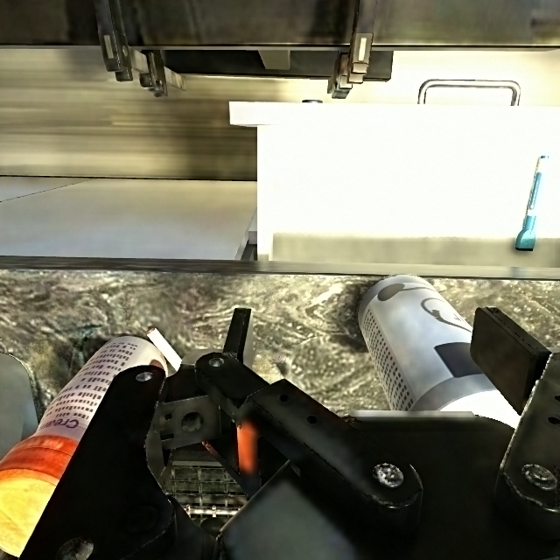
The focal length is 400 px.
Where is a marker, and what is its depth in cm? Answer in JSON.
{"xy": [537, 191], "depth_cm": 50.4}
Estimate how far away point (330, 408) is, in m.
0.412
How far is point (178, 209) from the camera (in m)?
0.712
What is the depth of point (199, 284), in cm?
36.9
